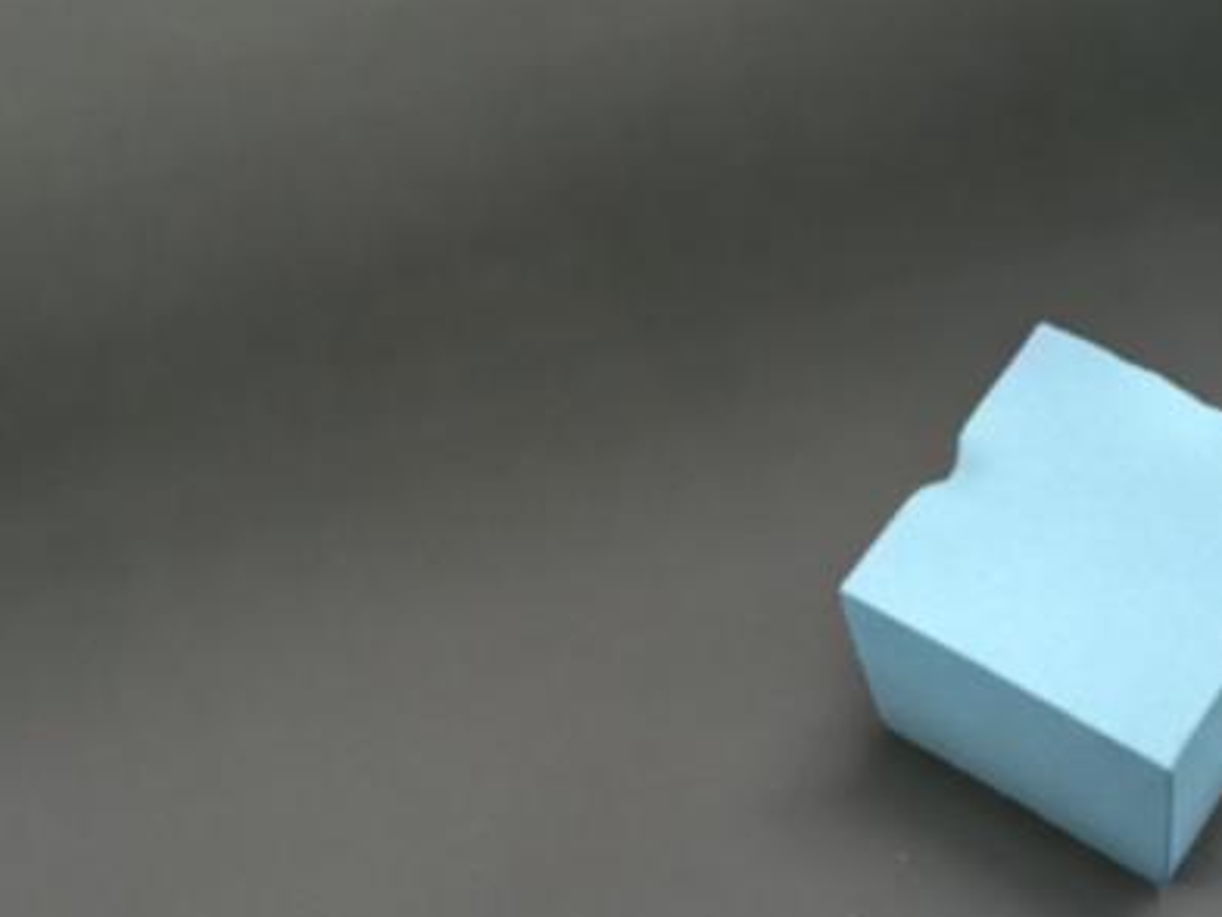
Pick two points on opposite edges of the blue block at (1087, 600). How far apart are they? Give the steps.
True size ≈ 7.8 cm
Edges: (982, 781), (1202, 403)
Size in the image = √((1202 − 982)² + (781 − 403)²) = 437 px
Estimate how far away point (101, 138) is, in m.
0.446
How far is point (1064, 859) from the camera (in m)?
0.285
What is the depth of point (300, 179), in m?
0.418
